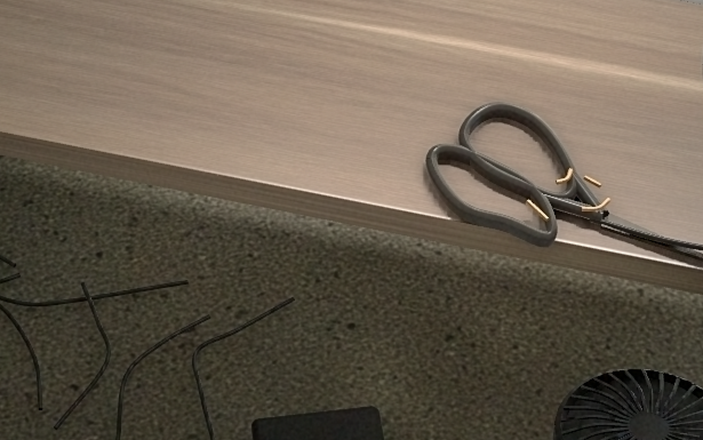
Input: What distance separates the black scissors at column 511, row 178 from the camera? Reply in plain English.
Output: It's 1.24 meters away.
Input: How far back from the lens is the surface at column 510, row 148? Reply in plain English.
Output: Roughly 1.27 meters from the viewpoint.
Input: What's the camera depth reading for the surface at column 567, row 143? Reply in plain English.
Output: 1.27 meters from the camera.
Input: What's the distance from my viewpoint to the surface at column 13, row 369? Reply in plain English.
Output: It's roughly 2.21 meters from the lens.
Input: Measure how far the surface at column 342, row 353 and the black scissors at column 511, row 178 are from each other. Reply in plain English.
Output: The distance is about 1.02 meters.
